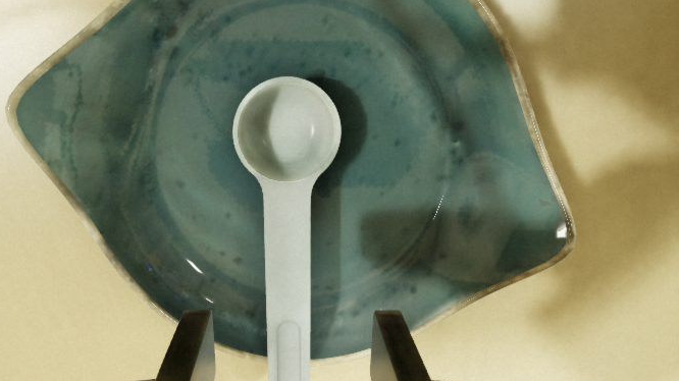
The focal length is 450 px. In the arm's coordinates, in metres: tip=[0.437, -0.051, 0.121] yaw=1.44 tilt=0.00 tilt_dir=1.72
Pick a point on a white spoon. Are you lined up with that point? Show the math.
White spoon: at (278, 131)
Going straight down, the gripper lands at: (289, 247)
Offset right in the picture: about -0.004 m
Offset up in the picture: about 0.046 m
Picture right, in the arm's axes = (cos(yaw), sin(yaw)) = (cos(1.44), sin(1.44)) = (0.130, 0.991)
Picture up, in the arm's axes = (-sin(yaw), cos(yaw)) = (-0.991, 0.130)
Move = offset right * picture right + offset up * picture up = -0.004 * (0.130, 0.991) + 0.046 * (-0.991, 0.130) = (-0.046, 0.002) m
Target = tip + move = (0.437, -0.051) + (-0.046, 0.002) = (0.391, -0.049) m
Distance to move = sqrt((-0.046)^2 + 0.002^2) = 0.046 m
Lined up (within 0.02 m)? 0.046 >= 0.02, so no
